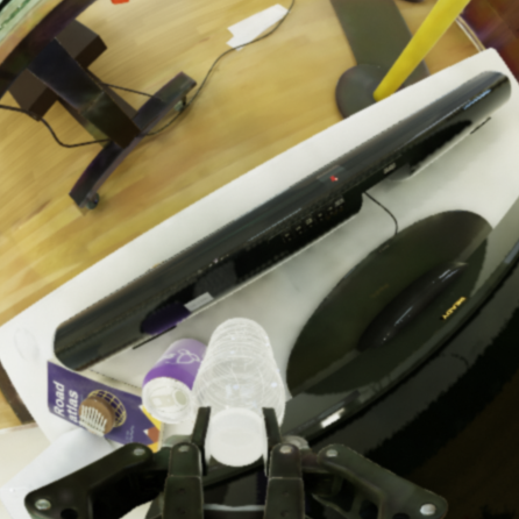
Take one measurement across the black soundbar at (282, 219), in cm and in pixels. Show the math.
Physical size ≈ 6.9 cm
Opposite edges: (270, 198), (301, 251)
Size in pixels = √((301 - 270)² + (251 - 198)²) = 61 px
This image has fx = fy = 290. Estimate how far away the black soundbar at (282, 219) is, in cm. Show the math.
Distance from the camera = focal length × physical size / size in pixels = 290 × 6.9 / 61 = 32.8 cm
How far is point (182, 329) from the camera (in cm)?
36.3
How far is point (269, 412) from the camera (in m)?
0.127
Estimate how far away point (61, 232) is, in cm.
105.0
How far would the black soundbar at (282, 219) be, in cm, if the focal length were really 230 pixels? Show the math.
Distance from the camera = focal length × physical size / size in pixels = 230 × 6.9 / 61 = 26.0 cm
